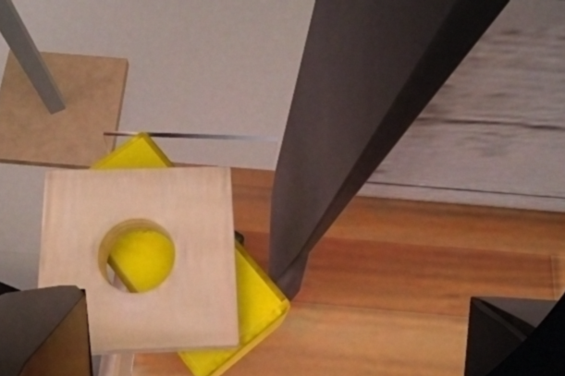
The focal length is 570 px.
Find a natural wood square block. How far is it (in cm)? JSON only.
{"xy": [201, 212], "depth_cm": 13.0}
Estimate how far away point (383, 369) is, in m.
0.212
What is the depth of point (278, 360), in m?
0.212
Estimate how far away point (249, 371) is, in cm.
21.1
